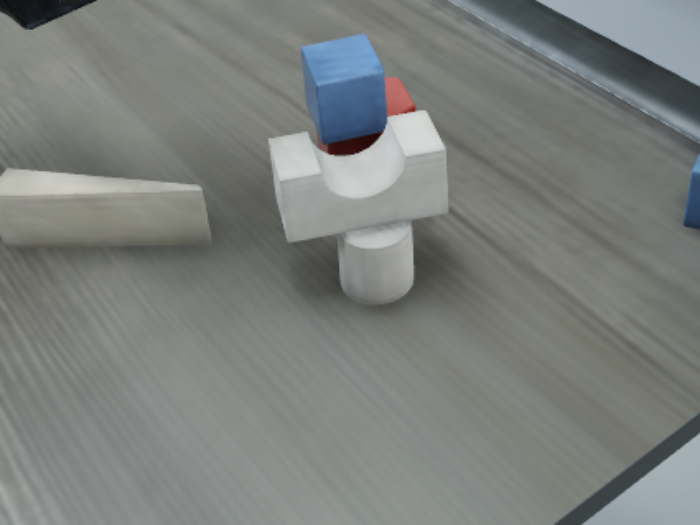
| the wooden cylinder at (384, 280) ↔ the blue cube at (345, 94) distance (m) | 0.074 |
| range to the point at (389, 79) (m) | 0.481 |
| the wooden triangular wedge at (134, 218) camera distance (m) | 0.461 |
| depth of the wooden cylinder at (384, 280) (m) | 0.427 |
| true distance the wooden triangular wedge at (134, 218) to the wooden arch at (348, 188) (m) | 0.100 |
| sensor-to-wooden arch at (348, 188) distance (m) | 0.417 |
